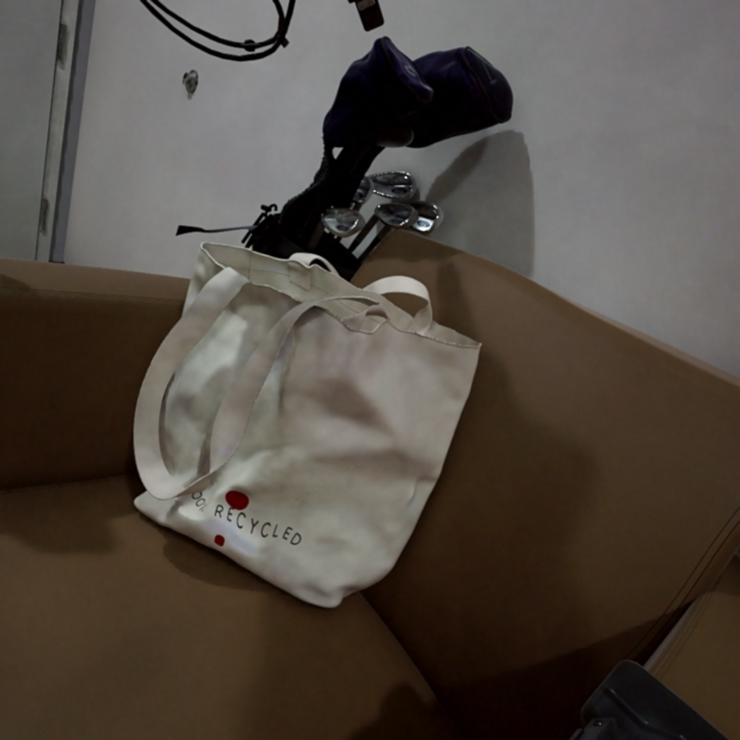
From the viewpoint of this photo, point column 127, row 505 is 60.1 centimetres away.
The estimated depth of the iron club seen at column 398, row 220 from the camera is 78.4 centimetres.
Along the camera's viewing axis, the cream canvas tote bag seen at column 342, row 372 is 47.2 centimetres out.
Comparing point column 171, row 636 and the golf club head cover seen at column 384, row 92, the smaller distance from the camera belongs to point column 171, row 636.
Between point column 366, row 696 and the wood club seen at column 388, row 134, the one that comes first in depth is point column 366, row 696.
